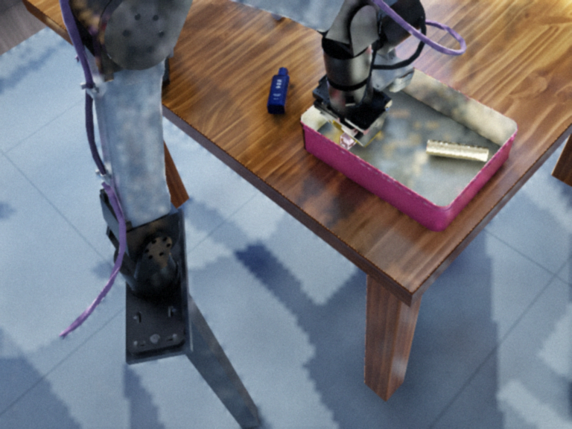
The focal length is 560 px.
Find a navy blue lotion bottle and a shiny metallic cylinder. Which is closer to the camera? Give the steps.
Navy blue lotion bottle: pixel (279, 89), depth ≈ 88.0 cm
Shiny metallic cylinder: pixel (447, 152), depth ≈ 78.1 cm
Compare the depths: 78.1 < 88.0
Closer to the camera: shiny metallic cylinder
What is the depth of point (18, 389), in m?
1.47
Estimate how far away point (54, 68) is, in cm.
216.6
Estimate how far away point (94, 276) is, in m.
1.63
